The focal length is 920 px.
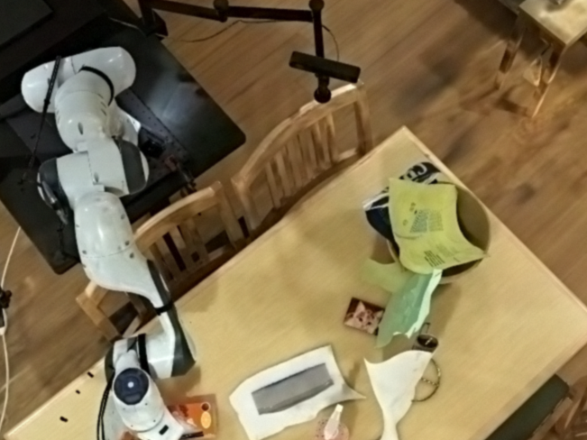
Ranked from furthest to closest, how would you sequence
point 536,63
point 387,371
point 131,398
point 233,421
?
point 536,63
point 233,421
point 387,371
point 131,398

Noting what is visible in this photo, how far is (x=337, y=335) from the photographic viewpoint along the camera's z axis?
2.339 meters

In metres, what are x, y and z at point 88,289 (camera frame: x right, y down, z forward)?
(-0.501, 0.169, 2.297)

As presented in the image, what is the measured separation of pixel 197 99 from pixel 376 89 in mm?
1146

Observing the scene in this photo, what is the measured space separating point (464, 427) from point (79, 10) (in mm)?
1495

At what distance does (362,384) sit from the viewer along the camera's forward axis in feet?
7.518

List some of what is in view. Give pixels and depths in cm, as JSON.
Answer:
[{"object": "green plastic bag", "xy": [400, 316], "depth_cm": 216.8}, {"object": "yellow green snack bag", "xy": [411, 204], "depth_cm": 216.3}, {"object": "wooden chair", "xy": [509, 437], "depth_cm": 255.8}]

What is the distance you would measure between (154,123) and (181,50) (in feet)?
3.839

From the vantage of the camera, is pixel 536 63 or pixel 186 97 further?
pixel 536 63

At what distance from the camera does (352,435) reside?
2246 mm

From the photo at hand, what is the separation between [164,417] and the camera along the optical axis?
1948 mm

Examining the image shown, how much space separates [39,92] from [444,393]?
119.5cm

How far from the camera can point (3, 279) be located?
321.8 centimetres

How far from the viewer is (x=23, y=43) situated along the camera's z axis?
8.142ft

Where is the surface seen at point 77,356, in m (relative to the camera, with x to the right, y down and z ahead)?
(-0.712, 0.449, 3.121)

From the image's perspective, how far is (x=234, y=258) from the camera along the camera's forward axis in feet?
7.958

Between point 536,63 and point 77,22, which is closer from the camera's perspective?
point 77,22

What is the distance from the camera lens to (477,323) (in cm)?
234.2
